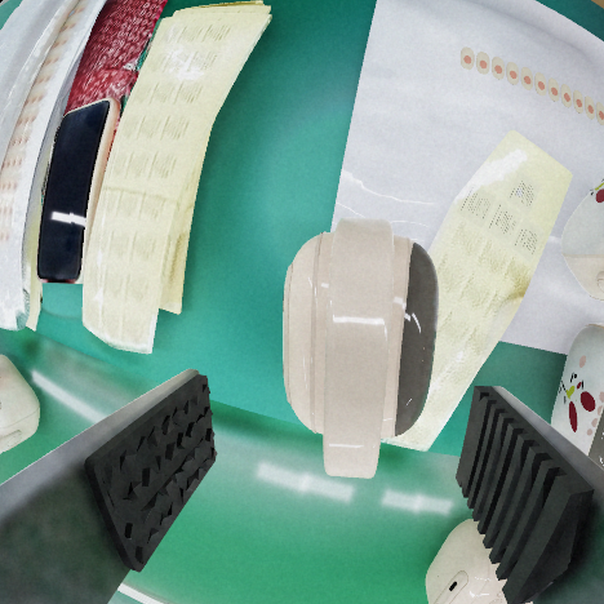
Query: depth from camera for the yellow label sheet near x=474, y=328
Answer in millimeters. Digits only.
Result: 200
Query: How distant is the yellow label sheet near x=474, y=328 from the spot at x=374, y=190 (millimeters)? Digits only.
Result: 115
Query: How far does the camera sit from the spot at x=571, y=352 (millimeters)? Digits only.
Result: 175
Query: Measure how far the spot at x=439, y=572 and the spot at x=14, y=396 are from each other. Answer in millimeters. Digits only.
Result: 459
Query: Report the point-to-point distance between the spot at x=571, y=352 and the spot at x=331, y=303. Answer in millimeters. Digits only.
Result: 199
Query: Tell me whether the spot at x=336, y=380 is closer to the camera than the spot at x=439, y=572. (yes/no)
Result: Yes.
